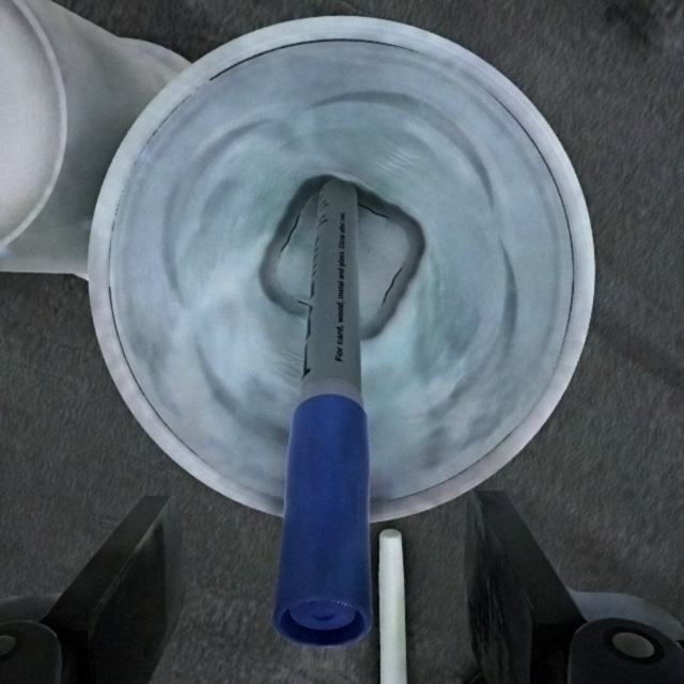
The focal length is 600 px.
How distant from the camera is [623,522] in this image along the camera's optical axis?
0.254 m

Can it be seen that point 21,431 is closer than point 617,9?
No

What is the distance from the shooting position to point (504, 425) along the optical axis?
0.416ft

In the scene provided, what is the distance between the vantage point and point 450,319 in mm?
179

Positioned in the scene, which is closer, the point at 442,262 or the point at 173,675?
the point at 442,262

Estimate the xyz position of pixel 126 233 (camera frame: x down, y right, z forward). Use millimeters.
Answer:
(-22, -44, 123)

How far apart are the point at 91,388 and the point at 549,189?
19.9cm

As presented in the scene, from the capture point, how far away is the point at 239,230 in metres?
0.192

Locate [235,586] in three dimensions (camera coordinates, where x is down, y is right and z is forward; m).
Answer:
(0.106, -0.046, 0.264)

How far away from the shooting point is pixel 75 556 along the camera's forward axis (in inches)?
10.19

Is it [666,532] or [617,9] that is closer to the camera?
[617,9]

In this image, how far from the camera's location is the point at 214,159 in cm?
14.3

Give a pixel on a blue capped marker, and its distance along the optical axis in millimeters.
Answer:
(337, 242), 182 millimeters

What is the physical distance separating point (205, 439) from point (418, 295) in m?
0.112

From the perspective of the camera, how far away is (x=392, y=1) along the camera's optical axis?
22.2 centimetres

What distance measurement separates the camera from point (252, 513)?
25.5cm

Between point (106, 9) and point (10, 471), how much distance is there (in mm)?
187

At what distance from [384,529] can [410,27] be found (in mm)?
201
